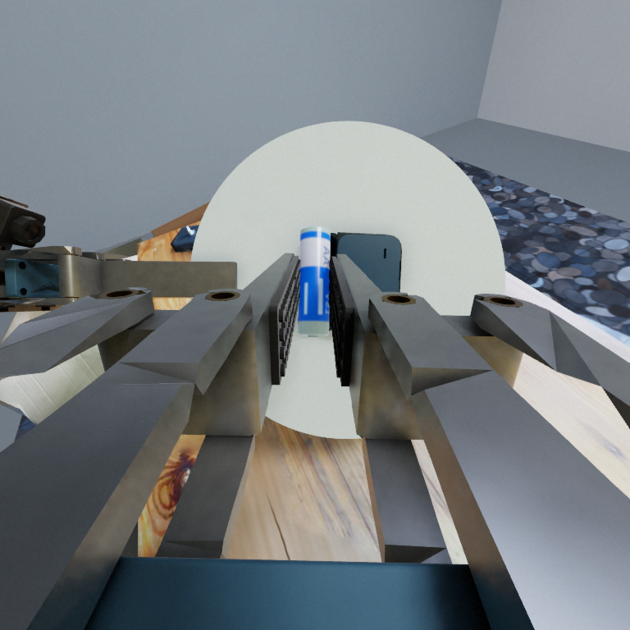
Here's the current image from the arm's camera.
1. Give me the depth of the spot at pixel (302, 200).
Around 185 millimeters.
2. whether the spot at pixel (360, 262) is farther from the viewer than the spot at pixel (442, 326)
Yes or no?
Yes.
3. I'd like to know the distance between the spot at pixel (504, 458) and the spot at pixel (20, 261).
Around 240 millimeters.
4. I'd like the distance from the camera to the spot at pixel (20, 261).
Around 168 millimeters.
5. How far does the spot at pixel (360, 262) sit from the spot at pixel (320, 160)?
Around 71 millimeters.
6. How far from the camera would you say the spot at pixel (617, 395) is?
Around 28 millimeters.
7. Given the spot at pixel (504, 458) and the spot at pixel (320, 160), return the one closer to the camera.
The spot at pixel (504, 458).
